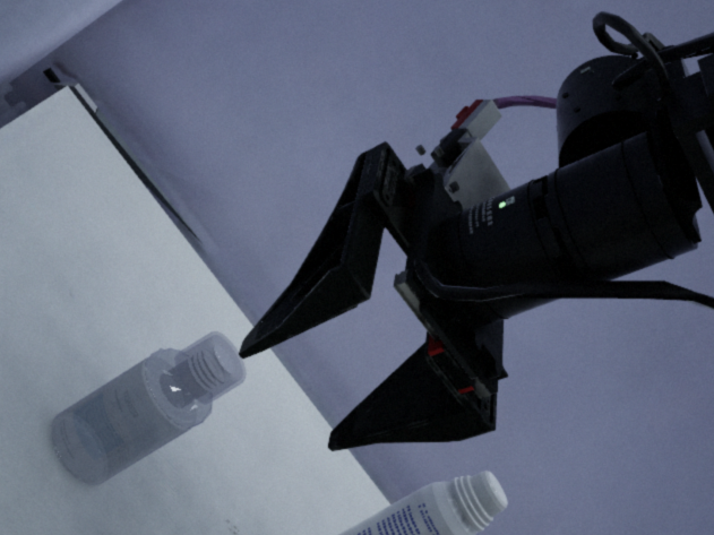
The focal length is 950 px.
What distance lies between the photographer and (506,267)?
16.94 inches

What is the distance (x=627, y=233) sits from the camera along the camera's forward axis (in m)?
0.407

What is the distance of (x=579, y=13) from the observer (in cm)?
81.7

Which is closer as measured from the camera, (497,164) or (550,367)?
(497,164)

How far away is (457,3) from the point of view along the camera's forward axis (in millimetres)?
814

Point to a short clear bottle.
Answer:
[148,413]

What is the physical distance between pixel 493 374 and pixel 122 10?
528 millimetres

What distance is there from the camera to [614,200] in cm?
40.6

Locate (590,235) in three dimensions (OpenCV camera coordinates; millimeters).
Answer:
(102, -14, 413)

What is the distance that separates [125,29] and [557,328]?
19.16 inches

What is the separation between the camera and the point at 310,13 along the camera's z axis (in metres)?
0.817

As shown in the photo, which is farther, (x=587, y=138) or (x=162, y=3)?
(x=162, y=3)

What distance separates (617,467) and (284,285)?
393mm

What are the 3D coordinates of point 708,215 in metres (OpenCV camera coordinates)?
(0.327, -0.048, 0.880)

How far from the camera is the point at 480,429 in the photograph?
0.465 metres

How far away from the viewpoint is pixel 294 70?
0.834 meters

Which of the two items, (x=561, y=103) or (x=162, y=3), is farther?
(x=162, y=3)

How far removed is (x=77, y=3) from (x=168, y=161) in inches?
11.43
